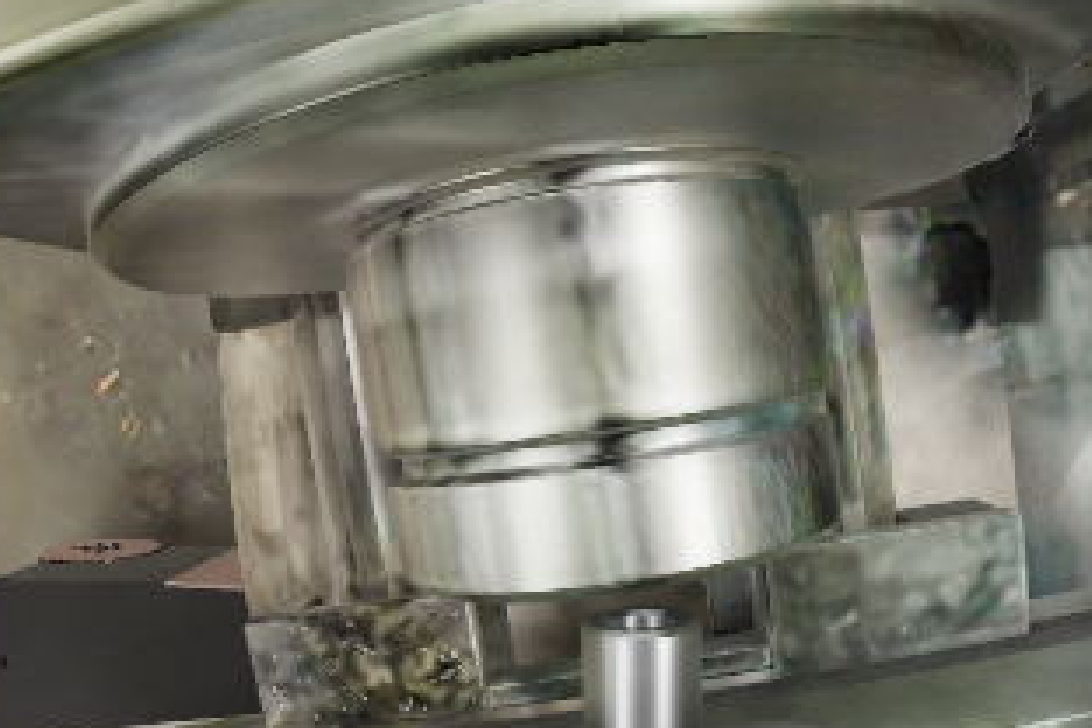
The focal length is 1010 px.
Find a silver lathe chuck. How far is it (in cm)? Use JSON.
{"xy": [551, 435], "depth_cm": 12.2}
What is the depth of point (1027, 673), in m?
0.21
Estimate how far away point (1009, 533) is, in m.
0.23
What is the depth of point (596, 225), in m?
0.12
